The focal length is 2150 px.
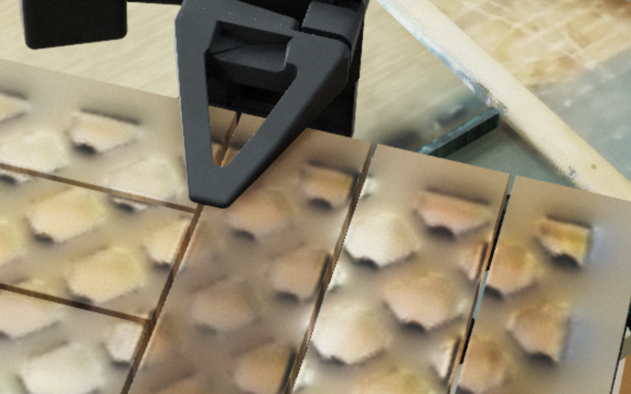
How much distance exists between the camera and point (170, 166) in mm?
788

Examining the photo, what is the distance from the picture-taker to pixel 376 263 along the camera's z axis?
761mm

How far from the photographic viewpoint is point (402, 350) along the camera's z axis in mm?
737

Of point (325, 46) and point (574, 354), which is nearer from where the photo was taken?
point (574, 354)

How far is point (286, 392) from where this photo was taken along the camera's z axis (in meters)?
0.725

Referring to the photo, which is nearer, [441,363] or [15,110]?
[441,363]

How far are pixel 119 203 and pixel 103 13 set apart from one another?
113 mm

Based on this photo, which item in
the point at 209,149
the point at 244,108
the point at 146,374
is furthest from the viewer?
the point at 244,108

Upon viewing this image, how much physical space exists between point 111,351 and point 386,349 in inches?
3.69

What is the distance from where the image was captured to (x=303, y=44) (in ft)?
2.622

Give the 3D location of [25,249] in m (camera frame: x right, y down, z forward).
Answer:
(-0.102, 0.019, 0.759)

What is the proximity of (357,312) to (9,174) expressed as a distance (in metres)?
0.140

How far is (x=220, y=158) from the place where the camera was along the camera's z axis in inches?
31.34

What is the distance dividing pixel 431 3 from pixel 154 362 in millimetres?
494

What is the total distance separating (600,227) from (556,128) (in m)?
0.347

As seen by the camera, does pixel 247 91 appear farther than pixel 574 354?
Yes

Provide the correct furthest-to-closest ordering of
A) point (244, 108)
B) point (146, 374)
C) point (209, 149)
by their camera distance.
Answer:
point (244, 108)
point (209, 149)
point (146, 374)

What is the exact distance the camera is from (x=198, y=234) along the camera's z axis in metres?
0.767

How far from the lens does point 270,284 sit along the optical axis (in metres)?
0.753

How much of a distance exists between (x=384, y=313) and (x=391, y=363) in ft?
0.070

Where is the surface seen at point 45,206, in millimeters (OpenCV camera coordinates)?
(-97, 4, 772)

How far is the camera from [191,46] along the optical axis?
0.801 metres

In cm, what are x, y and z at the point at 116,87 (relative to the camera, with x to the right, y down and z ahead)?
(-7.5, -4.1, 81.2)
